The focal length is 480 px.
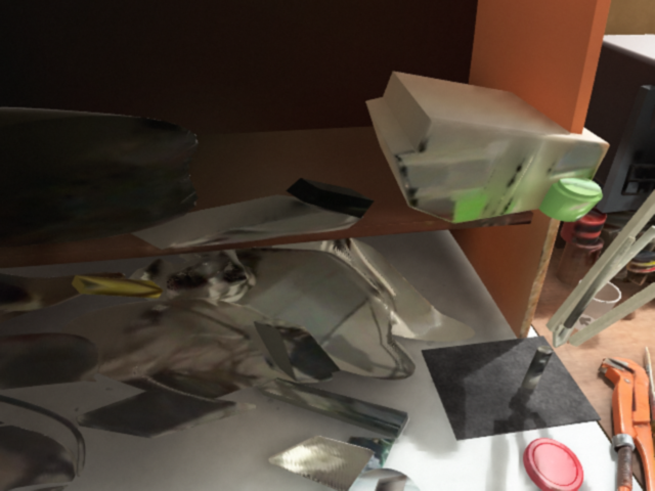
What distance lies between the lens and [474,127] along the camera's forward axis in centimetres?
51.0

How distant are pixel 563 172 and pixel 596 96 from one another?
0.338 m

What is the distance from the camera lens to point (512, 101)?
645 millimetres

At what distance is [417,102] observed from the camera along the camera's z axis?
539 millimetres

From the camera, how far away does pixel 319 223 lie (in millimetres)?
564

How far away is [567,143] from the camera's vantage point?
1.775 feet

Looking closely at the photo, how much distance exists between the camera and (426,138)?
50.6cm

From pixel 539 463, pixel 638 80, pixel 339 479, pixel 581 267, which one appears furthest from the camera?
pixel 581 267

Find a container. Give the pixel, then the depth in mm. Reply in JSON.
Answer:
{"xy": [471, 168], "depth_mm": 537}

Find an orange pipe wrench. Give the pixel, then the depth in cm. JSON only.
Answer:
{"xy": [636, 410], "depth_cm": 62.3}

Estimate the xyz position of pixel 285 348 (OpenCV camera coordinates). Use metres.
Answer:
(-0.058, 0.141, 0.654)

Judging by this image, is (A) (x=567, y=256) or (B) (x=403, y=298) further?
(A) (x=567, y=256)

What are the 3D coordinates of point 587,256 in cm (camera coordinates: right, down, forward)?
(44.8, 1.9, 82.0)

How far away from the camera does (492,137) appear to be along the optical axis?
519 millimetres

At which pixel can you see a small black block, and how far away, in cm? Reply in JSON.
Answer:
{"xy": [347, 198], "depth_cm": 55.1}

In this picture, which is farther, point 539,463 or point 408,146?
point 539,463

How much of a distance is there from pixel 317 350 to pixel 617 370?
1.398 feet

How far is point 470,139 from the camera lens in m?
0.515

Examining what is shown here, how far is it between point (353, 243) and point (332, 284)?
0.078 m

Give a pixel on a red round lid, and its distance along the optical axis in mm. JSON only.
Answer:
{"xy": [557, 457], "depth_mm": 576}

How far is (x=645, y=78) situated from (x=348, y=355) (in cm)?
59.4
